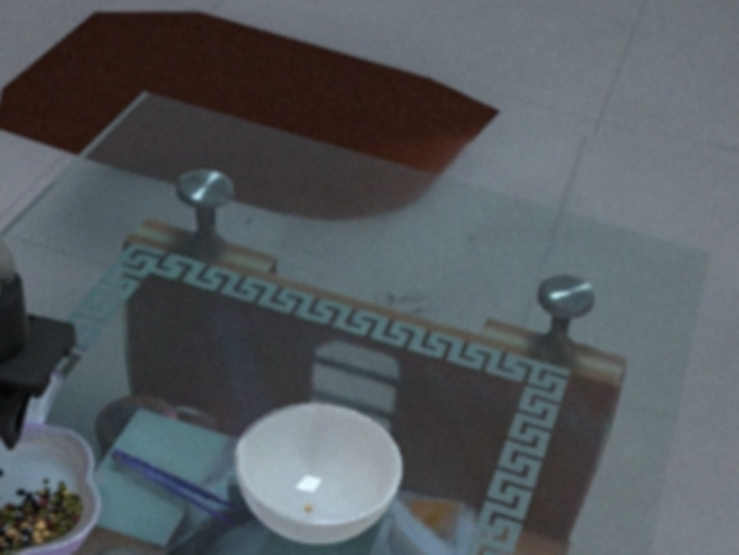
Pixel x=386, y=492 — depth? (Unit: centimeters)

90.3 cm

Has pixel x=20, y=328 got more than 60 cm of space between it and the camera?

yes

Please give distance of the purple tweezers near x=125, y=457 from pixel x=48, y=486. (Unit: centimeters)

6.0 cm

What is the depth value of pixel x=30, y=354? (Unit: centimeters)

83.9 cm

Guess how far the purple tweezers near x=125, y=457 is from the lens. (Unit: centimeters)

94.8 cm

